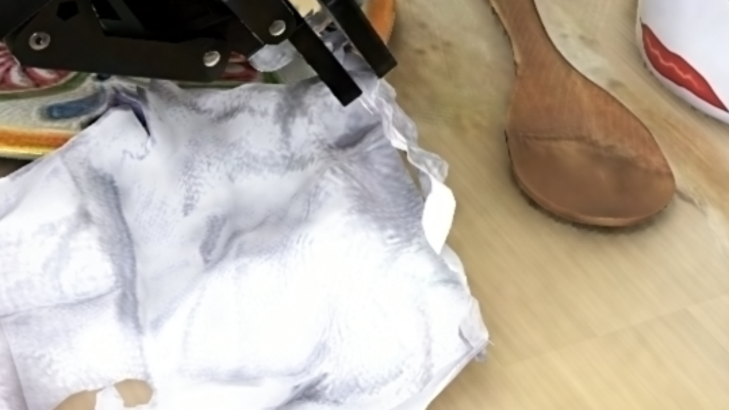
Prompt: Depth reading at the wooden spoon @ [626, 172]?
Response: Around 579 mm.

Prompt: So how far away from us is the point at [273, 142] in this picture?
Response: I'd estimate 506 mm.

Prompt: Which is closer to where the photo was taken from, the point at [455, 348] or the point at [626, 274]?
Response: The point at [455, 348] is nearer.

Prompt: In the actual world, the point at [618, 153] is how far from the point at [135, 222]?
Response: Somewhere around 197 mm.

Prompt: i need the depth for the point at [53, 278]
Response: Approximately 482 mm.

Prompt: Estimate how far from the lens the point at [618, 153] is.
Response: Close to 589 mm.

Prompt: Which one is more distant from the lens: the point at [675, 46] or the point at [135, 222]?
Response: The point at [675, 46] is further away.

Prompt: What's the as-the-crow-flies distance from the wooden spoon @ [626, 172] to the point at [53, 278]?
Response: roughly 227 mm

